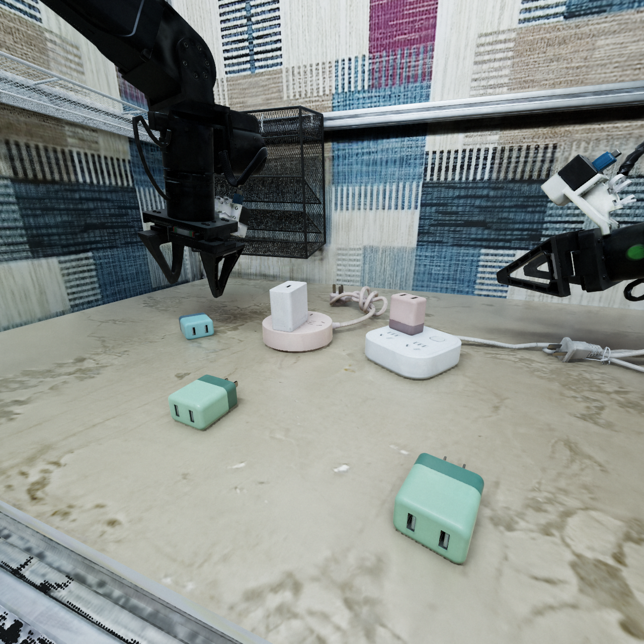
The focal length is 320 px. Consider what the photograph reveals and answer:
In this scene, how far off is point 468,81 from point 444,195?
211 millimetres

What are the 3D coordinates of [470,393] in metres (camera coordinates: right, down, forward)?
(0.154, 0.074, 0.330)

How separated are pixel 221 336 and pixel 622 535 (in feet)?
1.490

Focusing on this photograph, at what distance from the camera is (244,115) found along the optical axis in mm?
402

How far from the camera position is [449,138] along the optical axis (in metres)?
0.672

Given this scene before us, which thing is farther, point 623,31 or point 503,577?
point 623,31

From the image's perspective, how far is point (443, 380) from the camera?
0.357 meters

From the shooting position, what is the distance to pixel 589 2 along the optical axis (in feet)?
1.758

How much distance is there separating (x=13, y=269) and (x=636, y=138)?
3.757ft

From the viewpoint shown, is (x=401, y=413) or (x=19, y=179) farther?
(x=19, y=179)

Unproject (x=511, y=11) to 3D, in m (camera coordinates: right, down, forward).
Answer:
(0.341, -0.558, 0.572)

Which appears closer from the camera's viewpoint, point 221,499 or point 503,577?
point 503,577

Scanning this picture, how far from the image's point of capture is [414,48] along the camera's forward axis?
63.8 cm

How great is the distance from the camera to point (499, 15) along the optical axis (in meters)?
0.579

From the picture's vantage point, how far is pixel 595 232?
1.057 feet

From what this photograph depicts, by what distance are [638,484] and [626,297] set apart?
0.702 feet

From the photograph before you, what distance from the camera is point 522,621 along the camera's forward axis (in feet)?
0.482
